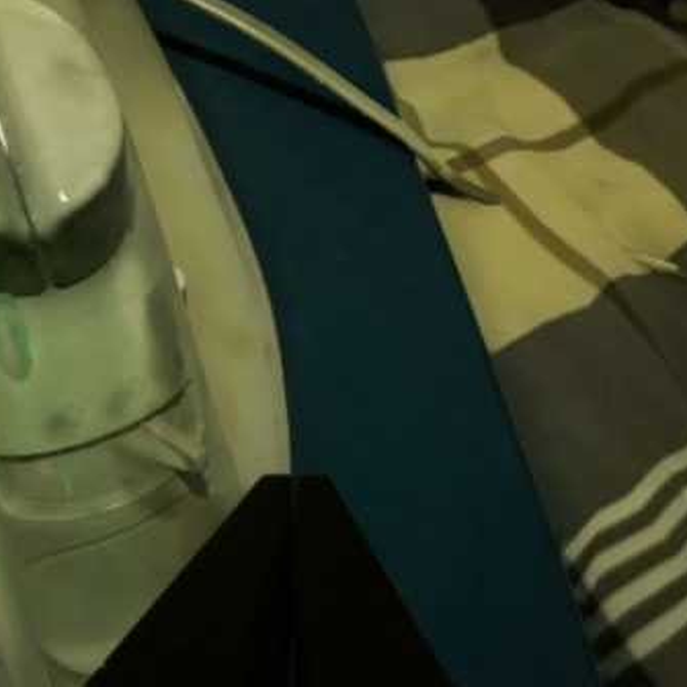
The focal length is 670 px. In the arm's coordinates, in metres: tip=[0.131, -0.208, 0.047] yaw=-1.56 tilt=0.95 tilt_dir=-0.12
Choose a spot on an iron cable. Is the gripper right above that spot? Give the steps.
Iron cable: at (267, 37)
Where the gripper would land: (261, 571)
Offset right in the image ~ -0.007 m
Offset up in the image ~ 0.184 m
Image right, in the arm's axes = (cos(yaw), sin(yaw)) = (cos(-1.56), sin(-1.56)) = (0.011, -1.000)
Image up, in the arm's axes = (-sin(yaw), cos(yaw)) = (1.000, 0.011)
Move = offset right * image right + offset up * image up = -0.007 * (0.011, -1.000) + 0.184 * (1.000, 0.011) = (0.184, 0.009) m
Target = tip + move = (0.131, -0.208) + (0.184, 0.009) = (0.315, -0.199) m
Distance to move = sqrt(0.184**2 + 0.009**2) = 0.184 m
Lined up (within 0.02 m)? 0.184 >= 0.02, so no
